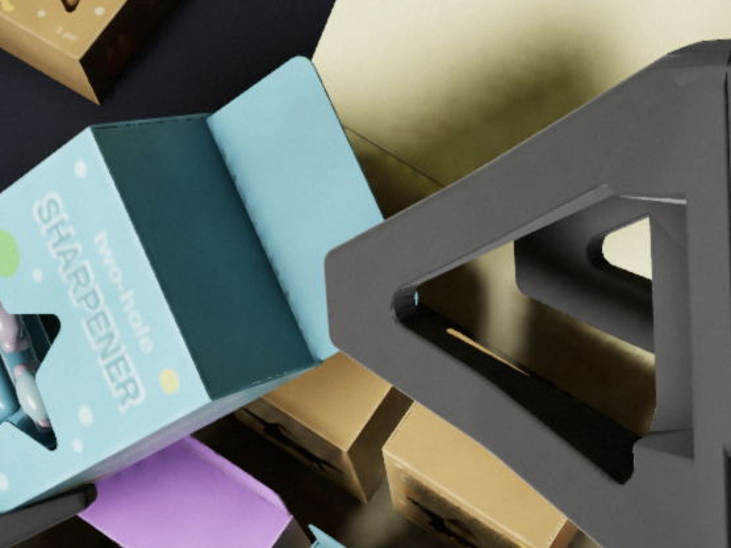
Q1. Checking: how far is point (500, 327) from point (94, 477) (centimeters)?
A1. Roughly 20 centimeters

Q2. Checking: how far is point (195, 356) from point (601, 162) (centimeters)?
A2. Roughly 10 centimeters

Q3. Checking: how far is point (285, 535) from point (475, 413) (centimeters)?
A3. Roughly 20 centimeters

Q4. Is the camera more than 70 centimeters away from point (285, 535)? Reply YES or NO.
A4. NO

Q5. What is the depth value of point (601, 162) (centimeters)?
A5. Roughly 18 centimeters

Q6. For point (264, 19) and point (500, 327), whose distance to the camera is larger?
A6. Point (264, 19)

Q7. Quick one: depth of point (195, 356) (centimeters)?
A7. Roughly 25 centimeters

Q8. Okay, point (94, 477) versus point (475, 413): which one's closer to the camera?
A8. Point (475, 413)

